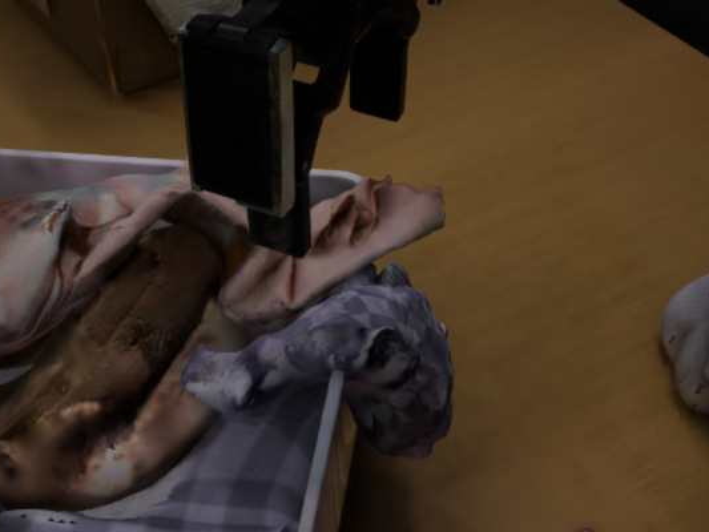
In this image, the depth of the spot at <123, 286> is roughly 59.5 cm.
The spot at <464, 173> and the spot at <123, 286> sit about 39.2 cm from each other.
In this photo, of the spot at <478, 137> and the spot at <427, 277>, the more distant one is the spot at <478, 137>.
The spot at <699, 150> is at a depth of 92.9 cm.
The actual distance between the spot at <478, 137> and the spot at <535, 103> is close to 7.1 cm.
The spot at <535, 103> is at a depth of 98.6 cm.
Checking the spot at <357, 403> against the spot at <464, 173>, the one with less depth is the spot at <357, 403>.
